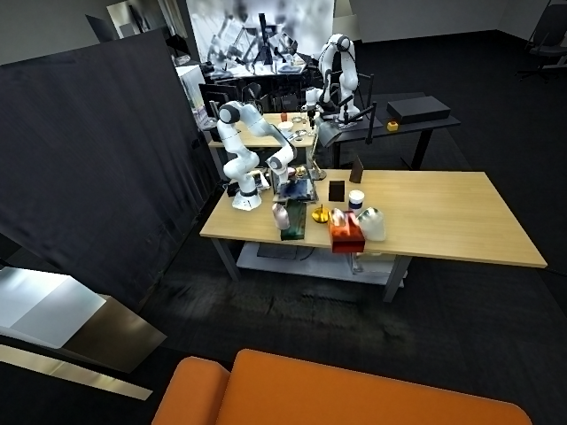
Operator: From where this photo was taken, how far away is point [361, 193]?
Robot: About 4.8 feet
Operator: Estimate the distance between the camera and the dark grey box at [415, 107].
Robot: About 7.3 feet
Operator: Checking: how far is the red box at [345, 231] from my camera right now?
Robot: About 4.3 feet
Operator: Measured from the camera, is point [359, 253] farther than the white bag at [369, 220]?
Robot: Yes
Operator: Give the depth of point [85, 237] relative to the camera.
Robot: About 4.9 feet
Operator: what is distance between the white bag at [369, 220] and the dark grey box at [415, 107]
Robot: About 5.4 feet
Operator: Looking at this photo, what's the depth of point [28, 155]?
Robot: About 3.9 feet
